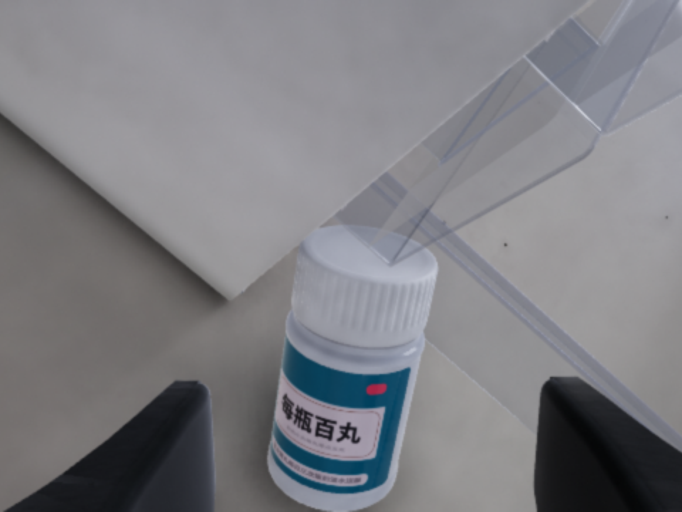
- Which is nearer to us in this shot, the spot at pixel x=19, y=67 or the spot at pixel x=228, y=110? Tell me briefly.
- The spot at pixel x=228, y=110 is closer.
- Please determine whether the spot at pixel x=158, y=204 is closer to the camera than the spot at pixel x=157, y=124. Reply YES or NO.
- NO
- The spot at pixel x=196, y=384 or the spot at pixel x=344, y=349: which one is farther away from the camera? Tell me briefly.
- That's the spot at pixel x=344, y=349.
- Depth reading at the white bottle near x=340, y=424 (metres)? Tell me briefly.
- Close to 0.203 metres.
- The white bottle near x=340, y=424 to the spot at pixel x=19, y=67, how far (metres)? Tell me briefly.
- 0.123 metres
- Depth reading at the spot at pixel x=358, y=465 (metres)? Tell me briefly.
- Its depth is about 0.209 metres.
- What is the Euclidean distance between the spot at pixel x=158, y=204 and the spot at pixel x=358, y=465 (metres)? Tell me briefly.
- Close to 0.090 metres.
